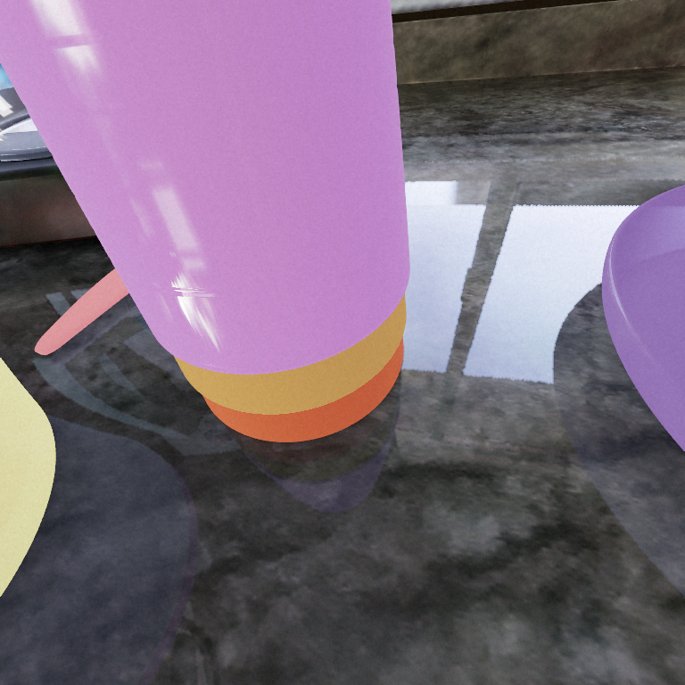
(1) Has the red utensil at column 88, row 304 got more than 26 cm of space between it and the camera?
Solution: No.
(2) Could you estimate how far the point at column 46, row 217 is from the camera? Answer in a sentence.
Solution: The point at column 46, row 217 sits 18.6 cm from the camera.
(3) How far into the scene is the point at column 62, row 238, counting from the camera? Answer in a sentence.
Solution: The depth at the point at column 62, row 238 is 19.4 cm.
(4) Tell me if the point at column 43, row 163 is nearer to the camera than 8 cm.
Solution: No.
